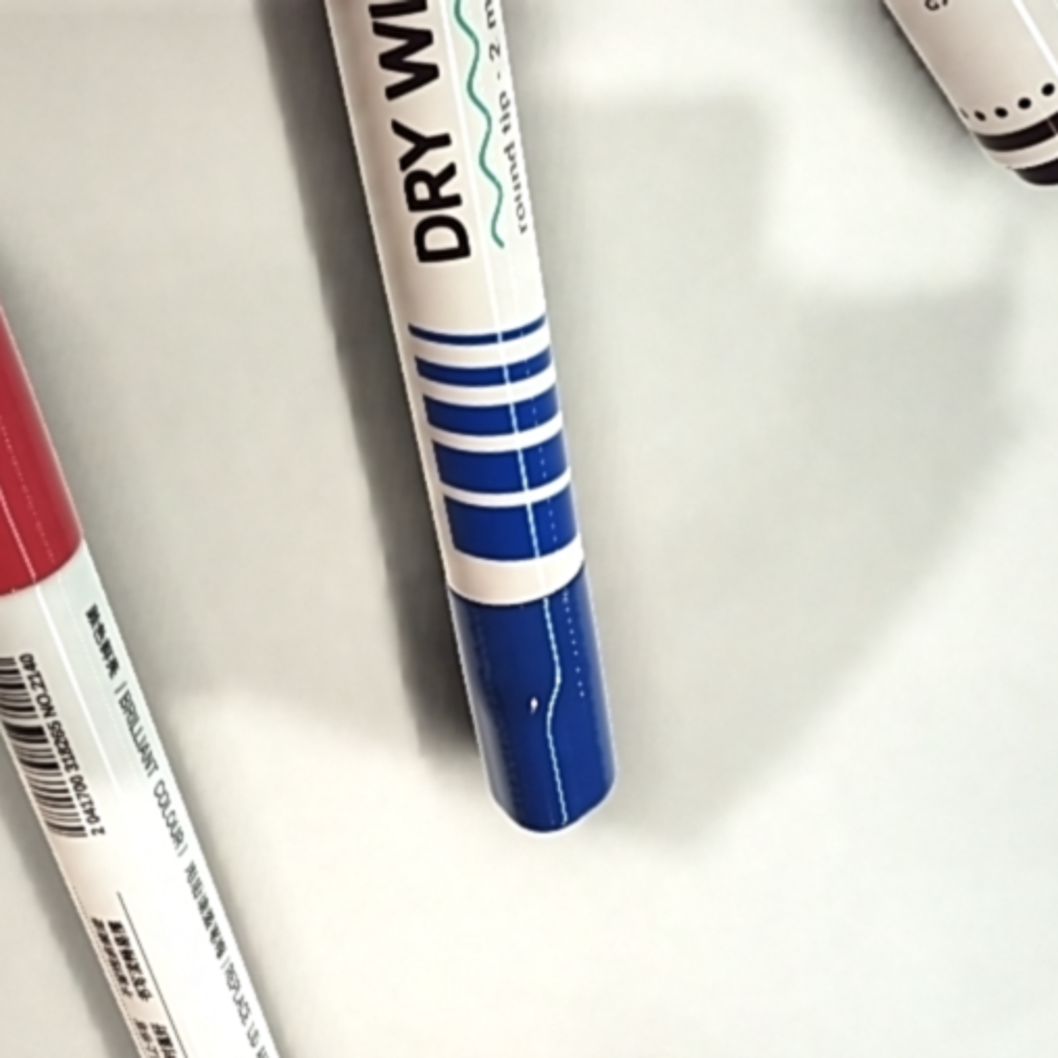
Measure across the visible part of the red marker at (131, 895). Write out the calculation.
Physical size ≈ 1.4 cm
Edge pixels: (81, 915), (206, 867)
Size in pixels = √((206 - 81)² + (915 - 867)²) = 134 px
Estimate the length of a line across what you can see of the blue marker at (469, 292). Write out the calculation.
Physical size ≈ 1.5 cm
Edge pixels: (389, 308), (541, 278)
Size in pixels = √((541 - 389)² + (308 - 278)²) = 155 px
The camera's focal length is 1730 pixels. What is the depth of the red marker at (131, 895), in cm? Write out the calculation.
Distance from the camera = focal length · physical size / size in pixels = 1730 · 1.4 / 134 = 18.1 cm
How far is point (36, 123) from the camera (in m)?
0.157
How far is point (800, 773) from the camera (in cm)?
22.1
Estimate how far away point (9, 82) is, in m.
0.154
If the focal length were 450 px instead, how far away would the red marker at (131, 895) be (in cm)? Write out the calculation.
Distance from the camera = focal length · physical size / size in pixels = 450 · 1.4 / 134 = 4.7 cm
